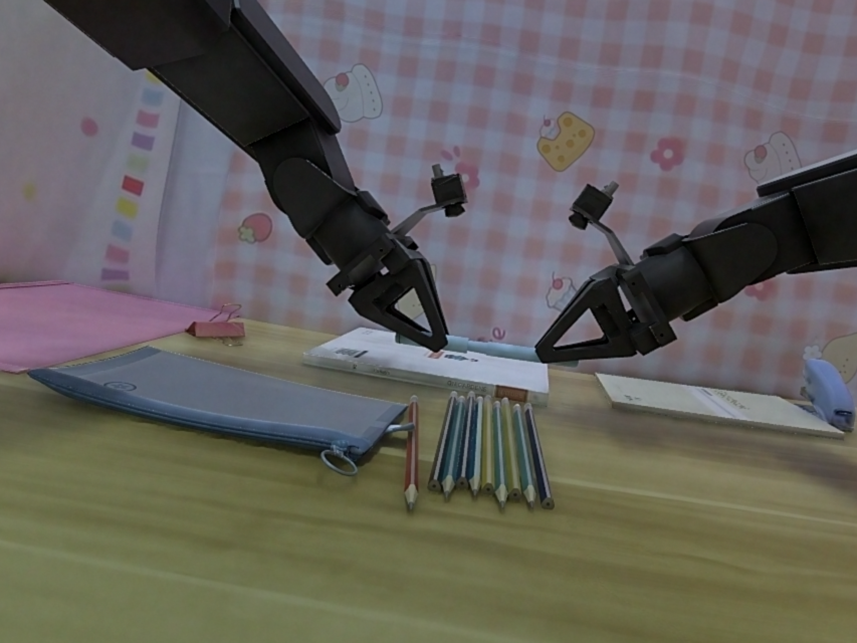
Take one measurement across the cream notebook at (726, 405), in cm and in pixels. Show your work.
Physical span: about 21.6 cm
Edge pixels: (600, 388), (819, 419)
Span in the image = sqrt((819 - 600)^2 + (419 - 388)^2) = 221 px
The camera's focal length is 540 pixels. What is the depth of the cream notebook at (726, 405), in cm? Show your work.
Distance from the camera = focal length * physical span / span in the image = 540 * 21.6 / 221 = 52.8 cm
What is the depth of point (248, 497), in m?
0.26
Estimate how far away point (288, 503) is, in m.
0.26
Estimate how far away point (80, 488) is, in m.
0.24
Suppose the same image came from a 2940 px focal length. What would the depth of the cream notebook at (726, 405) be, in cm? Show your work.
Distance from the camera = focal length * physical span / span in the image = 2940 * 21.6 / 221 = 287.3 cm
